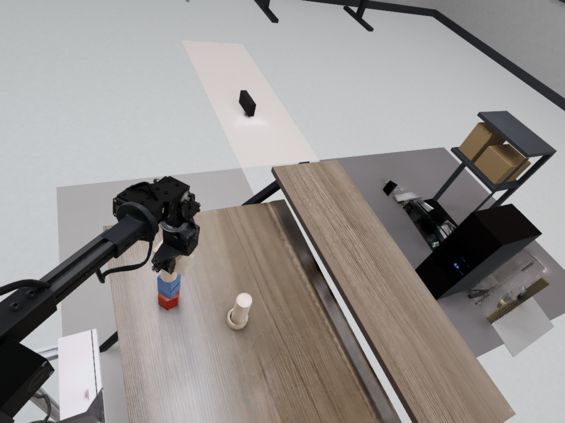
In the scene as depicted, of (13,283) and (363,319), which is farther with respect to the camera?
(363,319)

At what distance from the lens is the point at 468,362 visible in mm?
615

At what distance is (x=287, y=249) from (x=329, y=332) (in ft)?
0.719

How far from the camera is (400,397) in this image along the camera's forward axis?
556mm

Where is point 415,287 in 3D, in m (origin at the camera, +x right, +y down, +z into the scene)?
(0.270, 0.155, 0.697)

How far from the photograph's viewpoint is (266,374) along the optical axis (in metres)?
0.648

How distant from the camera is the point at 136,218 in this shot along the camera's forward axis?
38.7 cm

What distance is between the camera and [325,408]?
63.3cm

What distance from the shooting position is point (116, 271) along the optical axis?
0.409 m

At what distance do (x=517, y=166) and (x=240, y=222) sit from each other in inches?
56.65

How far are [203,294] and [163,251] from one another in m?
0.232

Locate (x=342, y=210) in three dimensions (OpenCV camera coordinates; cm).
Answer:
(13.8, -0.2, 79.4)

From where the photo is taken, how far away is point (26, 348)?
257mm

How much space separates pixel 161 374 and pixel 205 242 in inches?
11.60

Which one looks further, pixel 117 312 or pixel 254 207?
pixel 254 207

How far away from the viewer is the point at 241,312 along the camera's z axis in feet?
2.107

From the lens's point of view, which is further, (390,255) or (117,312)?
(390,255)
